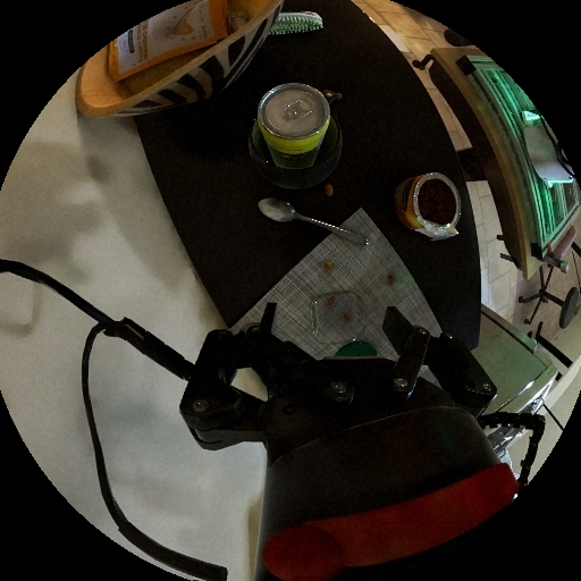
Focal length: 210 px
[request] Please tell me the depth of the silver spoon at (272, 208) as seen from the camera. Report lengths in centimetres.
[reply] I'd estimate 27.4 cm.
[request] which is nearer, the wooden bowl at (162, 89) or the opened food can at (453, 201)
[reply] the wooden bowl
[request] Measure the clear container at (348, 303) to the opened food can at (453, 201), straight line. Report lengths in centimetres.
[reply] I get 23.4 cm.
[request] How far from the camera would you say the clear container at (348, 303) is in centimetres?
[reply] It's 33.3 cm away.
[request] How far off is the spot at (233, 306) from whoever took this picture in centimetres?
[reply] I'd estimate 34.9 cm.
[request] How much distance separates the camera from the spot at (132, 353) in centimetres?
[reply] It's roughly 16.8 cm from the lens.
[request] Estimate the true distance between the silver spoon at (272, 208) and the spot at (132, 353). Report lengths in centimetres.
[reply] It's about 24.9 cm.
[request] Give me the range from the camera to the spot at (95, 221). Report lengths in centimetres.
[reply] I'd say 15.6 cm.
